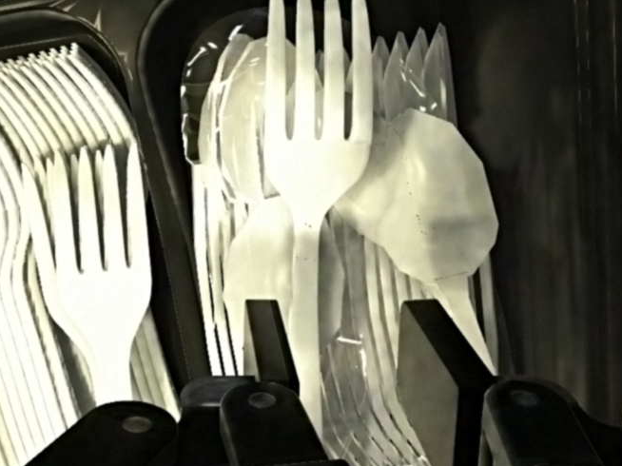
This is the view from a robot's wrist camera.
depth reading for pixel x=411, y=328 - 16.3 centimetres
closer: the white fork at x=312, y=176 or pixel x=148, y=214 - the white fork at x=312, y=176
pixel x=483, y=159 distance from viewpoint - 26.6 centimetres
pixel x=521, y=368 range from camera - 27.8 centimetres
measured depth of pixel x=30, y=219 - 23.1 centimetres
